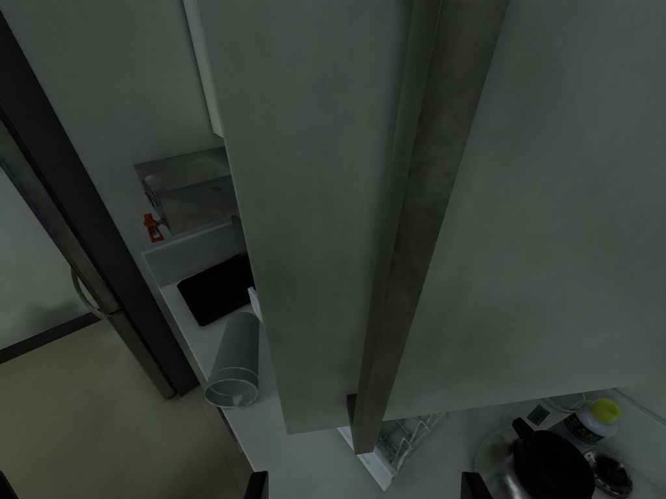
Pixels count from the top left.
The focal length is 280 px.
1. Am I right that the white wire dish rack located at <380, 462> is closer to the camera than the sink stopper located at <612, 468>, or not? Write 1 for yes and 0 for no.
1
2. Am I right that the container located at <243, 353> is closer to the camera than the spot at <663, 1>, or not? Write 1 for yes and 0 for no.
0
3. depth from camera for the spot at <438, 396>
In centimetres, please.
The depth is 21.4cm.
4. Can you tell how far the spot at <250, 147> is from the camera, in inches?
The spot at <250, 147> sits about 3.3in away.
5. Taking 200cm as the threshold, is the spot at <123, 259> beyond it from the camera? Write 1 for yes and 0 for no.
0
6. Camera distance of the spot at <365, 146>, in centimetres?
I'd say 8.8cm.
